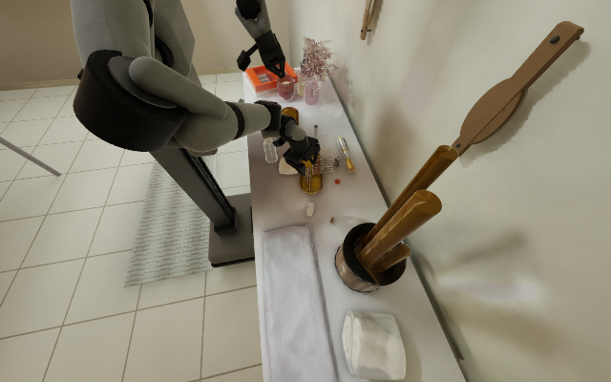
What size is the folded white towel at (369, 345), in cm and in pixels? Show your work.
True span ≈ 14.1 cm
Opposite edges: (342, 345), (403, 345)
Span in pixels = 403 − 342 = 61 px
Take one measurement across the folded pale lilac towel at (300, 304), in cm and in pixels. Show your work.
True span ≈ 15.5 cm
Opposite edges: (265, 308), (322, 303)
Span in pixels = √((322 − 265)² + (308 − 303)²) = 57 px
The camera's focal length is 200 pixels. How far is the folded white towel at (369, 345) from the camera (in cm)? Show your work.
Distance = focal length × true span / span in pixels = 200 × 14.1 / 61 = 46.2 cm
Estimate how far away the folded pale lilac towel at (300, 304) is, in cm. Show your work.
Distance = focal length × true span / span in pixels = 200 × 15.5 / 57 = 54.4 cm
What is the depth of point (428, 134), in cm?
52.2
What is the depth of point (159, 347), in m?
1.191
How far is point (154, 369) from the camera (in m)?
1.140
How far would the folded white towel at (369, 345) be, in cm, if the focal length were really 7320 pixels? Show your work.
Distance = focal length × true span / span in pixels = 7320 × 14.1 / 61 = 1692.0 cm
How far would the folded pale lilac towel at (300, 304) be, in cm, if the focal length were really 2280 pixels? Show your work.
Distance = focal length × true span / span in pixels = 2280 × 15.5 / 57 = 620.0 cm
